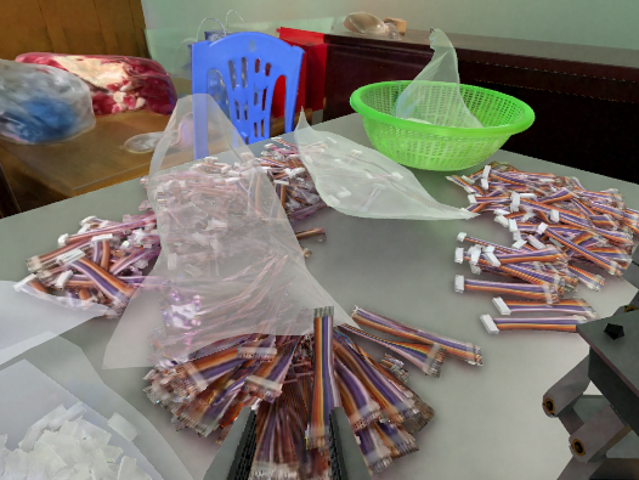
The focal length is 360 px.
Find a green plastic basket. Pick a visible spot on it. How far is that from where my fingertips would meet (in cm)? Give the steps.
Where the fingertips would meet: pixel (292, 429), depth ≈ 18.5 cm
Green plastic basket: pixel (418, 152), depth ≈ 60.7 cm
Ahead = object depth - fingertip depth = 60.7 - 18.5 = 42.2 cm
Right of the fingertips ≈ 19.5 cm
Down from the fingertips ≈ -26.7 cm
Straight-line distance = √(ahead² + right² + down²) = √(42.2² + 19.5² + (-26.7)²) = 53.6 cm
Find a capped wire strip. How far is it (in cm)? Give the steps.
Position in the image: (583, 308)
Opposite edges: (494, 304), (591, 307)
Apparent size = √((591 - 494)² + (307 - 304)²) = 97 px
Actual size ≈ 10.2 cm
Depth = focal length · actual size / apparent size = 360 · 10.2 / 97 = 37.9 cm
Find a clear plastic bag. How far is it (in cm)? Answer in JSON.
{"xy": [338, 179], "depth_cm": 45.1}
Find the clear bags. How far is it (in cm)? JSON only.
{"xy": [431, 100], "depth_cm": 61.5}
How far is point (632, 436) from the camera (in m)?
0.138
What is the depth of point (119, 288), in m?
0.353
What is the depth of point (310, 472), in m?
0.227
